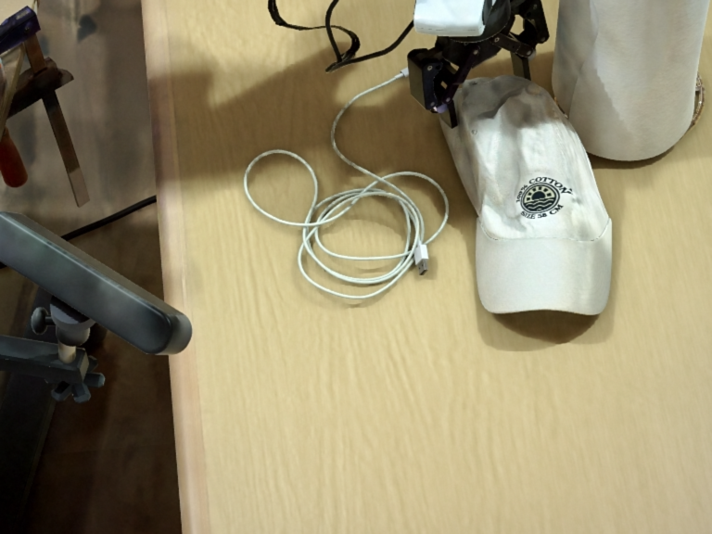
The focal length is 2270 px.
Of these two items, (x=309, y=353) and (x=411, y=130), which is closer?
(x=309, y=353)

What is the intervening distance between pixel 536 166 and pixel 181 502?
18.23 inches

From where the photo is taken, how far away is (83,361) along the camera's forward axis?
165.2 cm

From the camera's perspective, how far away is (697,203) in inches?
87.77

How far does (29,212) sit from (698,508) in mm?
1433

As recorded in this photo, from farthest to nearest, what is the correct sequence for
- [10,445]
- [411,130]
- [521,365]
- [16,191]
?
[16,191] → [10,445] → [411,130] → [521,365]

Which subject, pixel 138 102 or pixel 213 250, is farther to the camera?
pixel 138 102

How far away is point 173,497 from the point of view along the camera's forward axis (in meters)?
2.934

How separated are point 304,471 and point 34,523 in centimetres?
93.7

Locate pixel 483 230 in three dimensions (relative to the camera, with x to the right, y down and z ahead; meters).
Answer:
(0.123, -0.035, 2.194)

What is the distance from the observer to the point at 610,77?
7.156 feet

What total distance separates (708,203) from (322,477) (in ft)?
1.587

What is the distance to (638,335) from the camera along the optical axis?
214.2 cm

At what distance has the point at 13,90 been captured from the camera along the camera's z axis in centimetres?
241.7

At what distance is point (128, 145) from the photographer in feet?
10.736

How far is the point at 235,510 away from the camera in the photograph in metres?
2.046

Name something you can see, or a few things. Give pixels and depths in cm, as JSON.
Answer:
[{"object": "white charging cable", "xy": [419, 259], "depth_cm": 218.4}, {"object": "off-white cap", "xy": [546, 219], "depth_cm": 214.1}]

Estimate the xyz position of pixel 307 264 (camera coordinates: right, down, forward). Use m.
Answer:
(-0.047, -0.002, 2.201)
